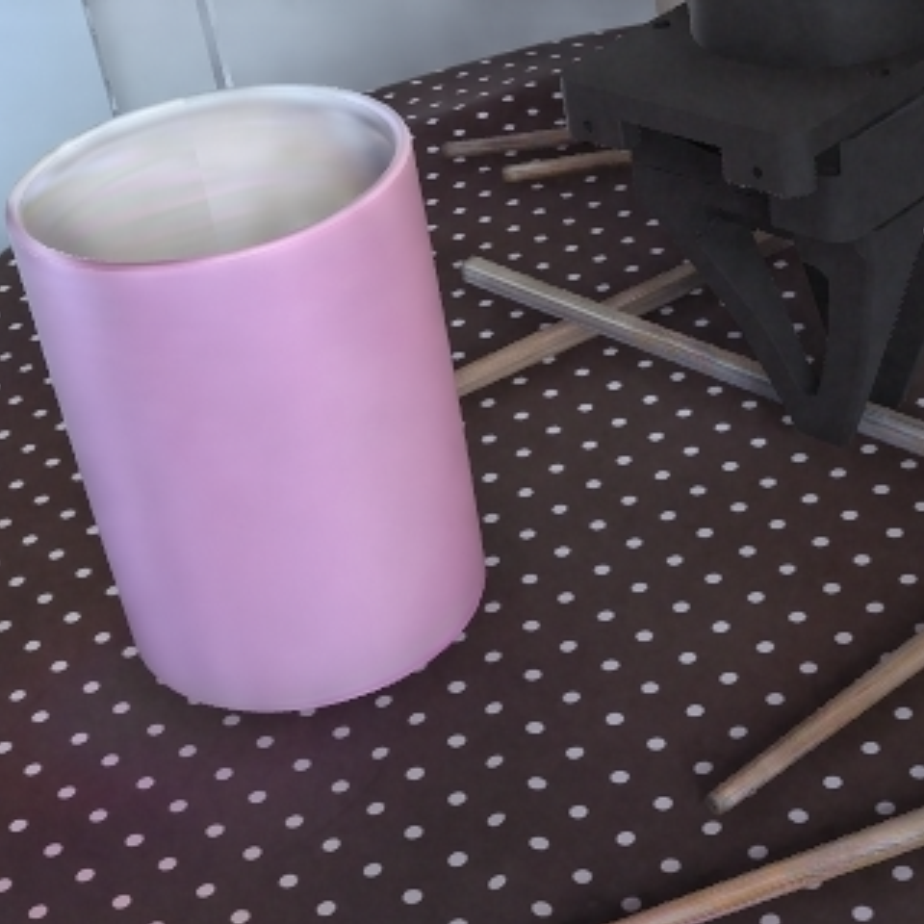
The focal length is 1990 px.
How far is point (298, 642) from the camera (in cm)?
41.5
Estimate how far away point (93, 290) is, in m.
0.372
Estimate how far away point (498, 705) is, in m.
0.418
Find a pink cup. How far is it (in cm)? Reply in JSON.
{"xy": [275, 379], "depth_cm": 38.0}
